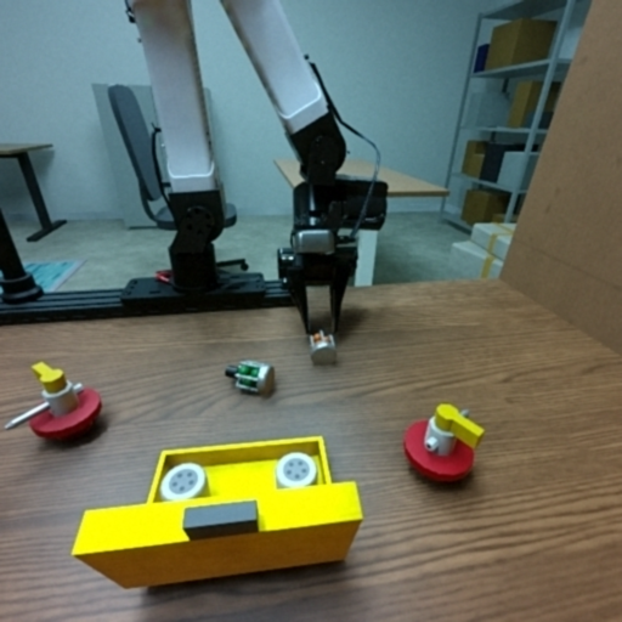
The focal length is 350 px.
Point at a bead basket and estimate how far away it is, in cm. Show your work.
Pixel: (320, 354)
Edges: (310, 348), (334, 348)
Size in pixels = 334 − 310 = 24 px
Physical size ≈ 2.8 cm
Depth = focal length × physical size / size in pixels = 350 × 2.8 / 24 = 40.8 cm
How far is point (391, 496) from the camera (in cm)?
26.5
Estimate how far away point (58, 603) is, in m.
0.203
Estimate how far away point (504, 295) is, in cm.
57.5
